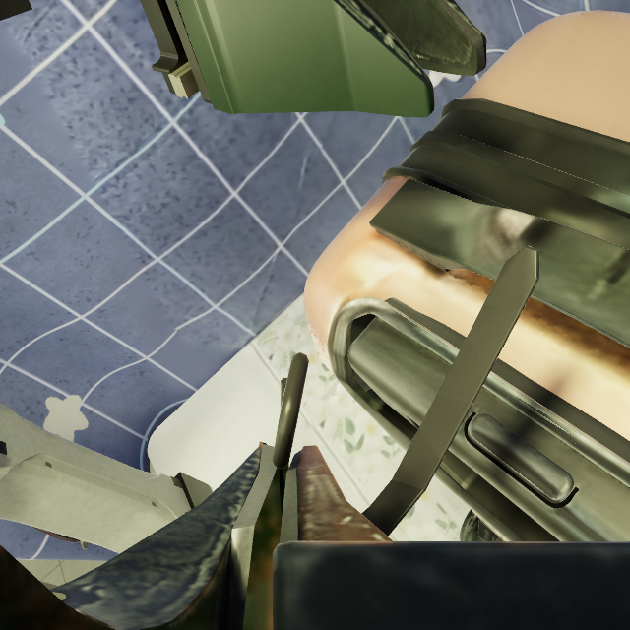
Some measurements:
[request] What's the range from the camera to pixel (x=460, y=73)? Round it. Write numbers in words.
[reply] Twenty-two centimetres.
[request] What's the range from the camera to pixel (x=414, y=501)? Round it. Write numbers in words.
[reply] Sixteen centimetres.
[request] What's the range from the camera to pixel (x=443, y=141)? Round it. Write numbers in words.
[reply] Twenty-nine centimetres.
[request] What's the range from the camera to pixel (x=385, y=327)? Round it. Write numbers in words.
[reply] Twenty-five centimetres.
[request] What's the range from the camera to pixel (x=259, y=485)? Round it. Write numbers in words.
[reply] Ten centimetres.
